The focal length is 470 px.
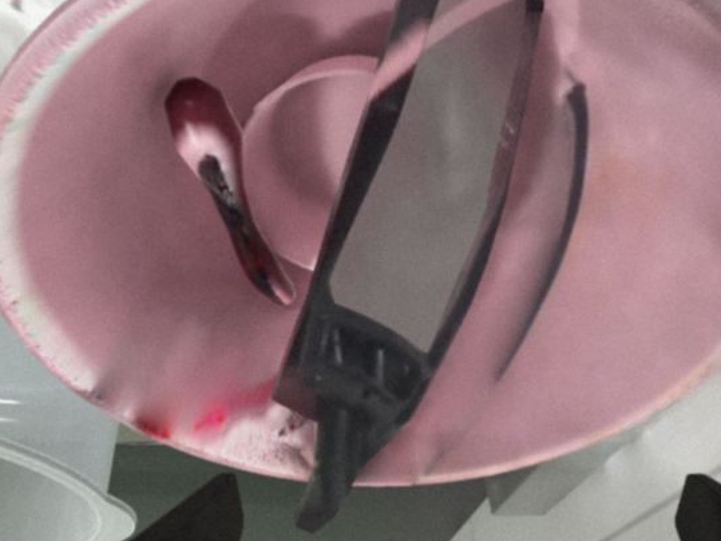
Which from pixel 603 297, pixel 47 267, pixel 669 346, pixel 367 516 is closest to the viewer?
pixel 47 267

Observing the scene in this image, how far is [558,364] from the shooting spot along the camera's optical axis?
0.882 ft

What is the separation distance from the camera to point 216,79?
23.7 centimetres

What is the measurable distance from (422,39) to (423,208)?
7.1 cm

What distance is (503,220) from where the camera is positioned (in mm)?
312

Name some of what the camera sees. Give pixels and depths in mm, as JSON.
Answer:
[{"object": "red utensil", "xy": [190, 106], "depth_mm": 190}]

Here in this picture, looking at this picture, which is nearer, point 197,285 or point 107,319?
point 107,319

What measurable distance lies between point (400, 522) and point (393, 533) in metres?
0.055

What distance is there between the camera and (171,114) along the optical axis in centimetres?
19.3

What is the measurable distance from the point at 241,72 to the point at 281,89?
5.5cm

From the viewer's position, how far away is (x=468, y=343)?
0.312 m

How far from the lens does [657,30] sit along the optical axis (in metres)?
0.129

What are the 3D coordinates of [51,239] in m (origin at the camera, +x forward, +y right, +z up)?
(0.175, -0.104, 0.011)

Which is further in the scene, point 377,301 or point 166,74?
point 377,301

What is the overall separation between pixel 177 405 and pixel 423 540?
2.434 feet

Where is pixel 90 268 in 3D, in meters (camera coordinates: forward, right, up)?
(0.200, -0.105, 0.001)

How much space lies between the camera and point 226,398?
265mm

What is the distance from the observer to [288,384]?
9.23 inches
